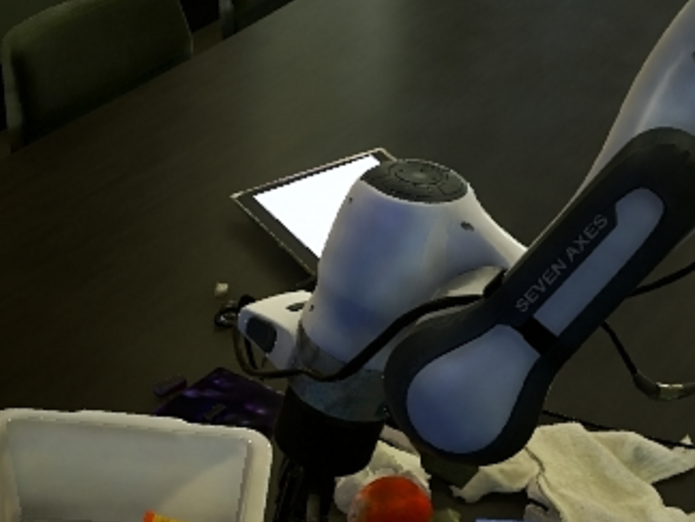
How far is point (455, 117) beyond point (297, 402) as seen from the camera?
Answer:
1.29 m
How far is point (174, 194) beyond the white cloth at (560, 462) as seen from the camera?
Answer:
0.54 m
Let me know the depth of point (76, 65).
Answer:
2.36 m
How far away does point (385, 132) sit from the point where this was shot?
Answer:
2.32 m
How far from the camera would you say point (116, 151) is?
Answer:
2.20 m
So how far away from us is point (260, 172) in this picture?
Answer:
2.17 m
